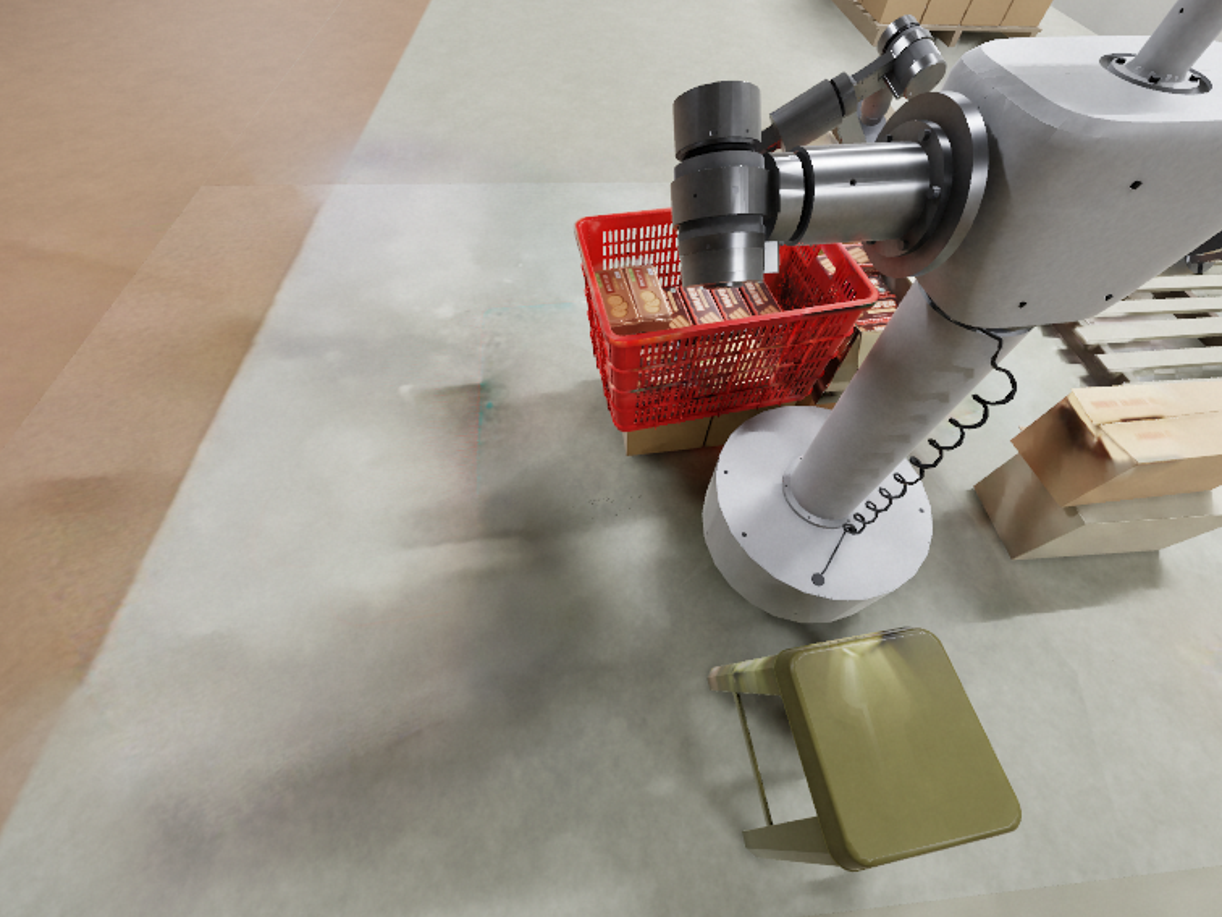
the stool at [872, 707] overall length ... 41.5 cm
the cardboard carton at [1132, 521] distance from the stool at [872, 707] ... 95.5 cm
